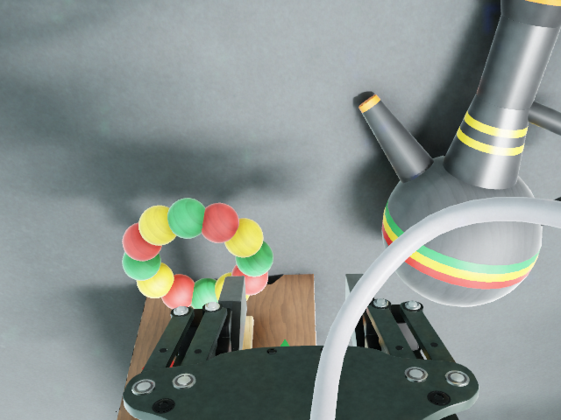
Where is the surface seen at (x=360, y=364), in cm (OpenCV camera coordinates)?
(2.1, 4.1, 15.1)

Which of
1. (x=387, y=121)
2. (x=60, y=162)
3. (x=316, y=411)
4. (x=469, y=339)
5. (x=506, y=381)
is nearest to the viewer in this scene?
(x=316, y=411)

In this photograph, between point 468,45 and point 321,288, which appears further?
point 321,288

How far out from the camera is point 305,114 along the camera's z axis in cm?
25.2

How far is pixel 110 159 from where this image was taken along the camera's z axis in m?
0.273

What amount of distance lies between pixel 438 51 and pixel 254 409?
0.163 metres

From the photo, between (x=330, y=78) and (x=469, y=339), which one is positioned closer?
(x=330, y=78)

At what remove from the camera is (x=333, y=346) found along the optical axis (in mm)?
73

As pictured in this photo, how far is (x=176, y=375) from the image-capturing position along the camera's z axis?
14.9cm

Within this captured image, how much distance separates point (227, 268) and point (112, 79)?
0.130m

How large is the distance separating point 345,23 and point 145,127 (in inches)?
4.00

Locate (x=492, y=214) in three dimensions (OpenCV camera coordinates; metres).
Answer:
(0.026, 0.001, 0.070)

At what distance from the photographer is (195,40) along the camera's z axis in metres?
0.229

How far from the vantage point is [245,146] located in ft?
0.871

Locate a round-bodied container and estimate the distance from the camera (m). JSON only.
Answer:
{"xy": [522, 24], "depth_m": 0.196}

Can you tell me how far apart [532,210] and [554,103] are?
0.679ft

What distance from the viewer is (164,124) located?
0.258 metres

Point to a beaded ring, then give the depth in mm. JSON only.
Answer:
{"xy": [245, 239], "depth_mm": 221}

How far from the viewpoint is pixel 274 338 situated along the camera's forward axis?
0.975ft
